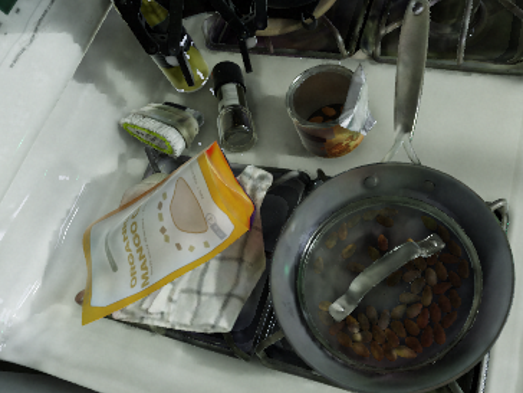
### Before I go further, how long is the spice jar at 236,134? Measure in inches. Round it. Don't use digits.
four inches

### The open can at 309,88 less wide than 8 inches? (Y/N)
Y

### What does the clear glass lid measure across? Measure in inches. Round it. Don't use digits.
seven inches

### Would you say the spice jar at 236,134 is wider than 3 inches? (Y/N)
N

### Camera distance of the spice jar at 236,134? Measure in inches. Round it. Don't use digits.
twenty inches

